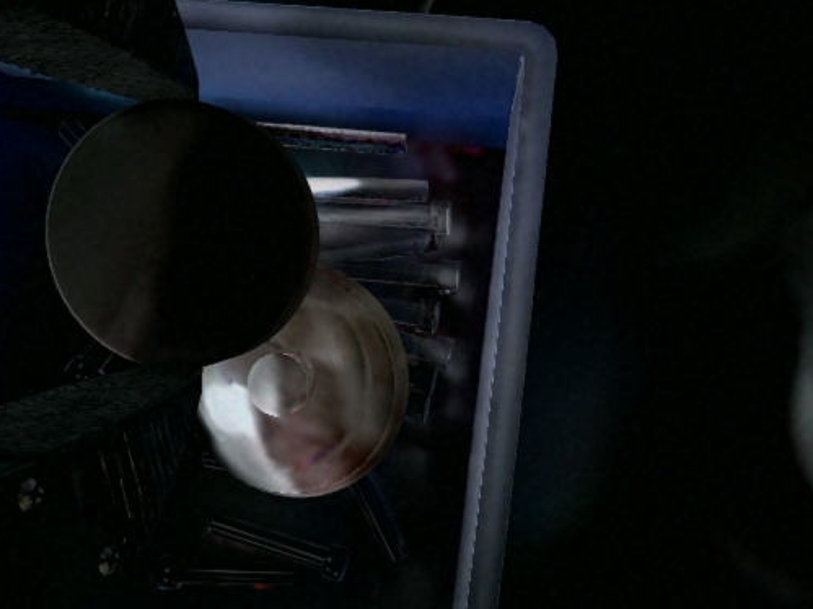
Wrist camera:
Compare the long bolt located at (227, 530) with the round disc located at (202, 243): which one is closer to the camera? the round disc
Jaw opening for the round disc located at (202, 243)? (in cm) 5.6 cm
